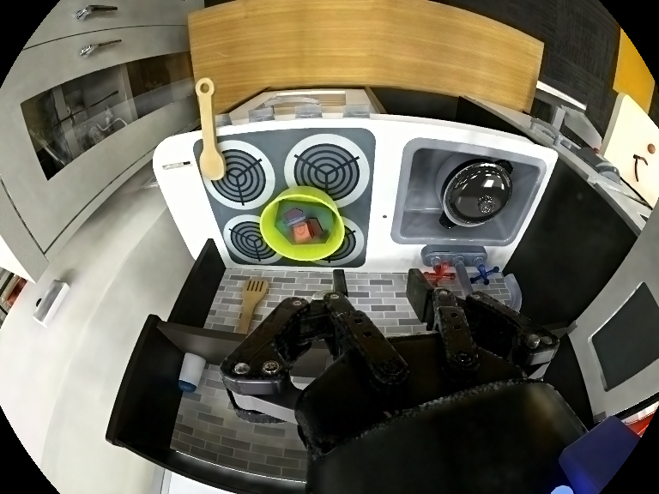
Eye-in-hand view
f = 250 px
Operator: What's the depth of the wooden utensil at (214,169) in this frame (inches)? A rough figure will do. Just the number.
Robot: 13
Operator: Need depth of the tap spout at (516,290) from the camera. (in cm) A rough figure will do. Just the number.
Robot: 29
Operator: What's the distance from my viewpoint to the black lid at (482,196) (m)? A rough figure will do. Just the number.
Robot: 0.33
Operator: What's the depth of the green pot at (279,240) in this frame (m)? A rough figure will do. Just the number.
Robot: 0.39
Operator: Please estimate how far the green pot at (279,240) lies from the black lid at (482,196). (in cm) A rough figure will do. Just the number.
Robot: 32
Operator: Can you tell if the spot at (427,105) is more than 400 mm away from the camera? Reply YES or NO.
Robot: YES.
